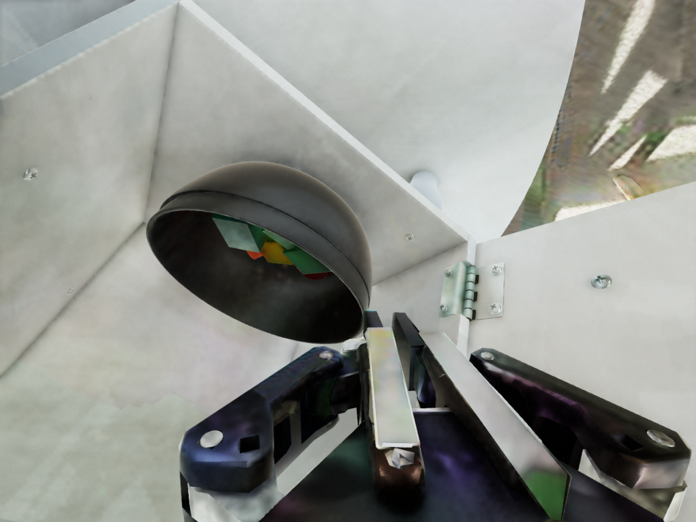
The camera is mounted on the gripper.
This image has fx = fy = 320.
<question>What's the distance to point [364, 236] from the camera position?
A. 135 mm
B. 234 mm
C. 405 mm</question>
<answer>B</answer>
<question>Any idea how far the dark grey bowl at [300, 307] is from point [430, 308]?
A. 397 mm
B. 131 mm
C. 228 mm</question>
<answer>B</answer>
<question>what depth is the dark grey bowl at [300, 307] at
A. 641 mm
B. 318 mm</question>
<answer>B</answer>
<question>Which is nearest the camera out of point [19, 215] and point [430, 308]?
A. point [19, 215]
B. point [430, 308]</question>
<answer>A</answer>
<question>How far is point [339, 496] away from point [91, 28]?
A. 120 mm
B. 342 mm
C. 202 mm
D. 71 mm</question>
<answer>C</answer>
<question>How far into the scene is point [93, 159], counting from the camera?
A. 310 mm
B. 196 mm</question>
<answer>B</answer>
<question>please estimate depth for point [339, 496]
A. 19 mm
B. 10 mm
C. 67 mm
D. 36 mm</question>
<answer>C</answer>
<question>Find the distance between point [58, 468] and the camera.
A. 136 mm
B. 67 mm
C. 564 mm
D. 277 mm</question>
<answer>D</answer>
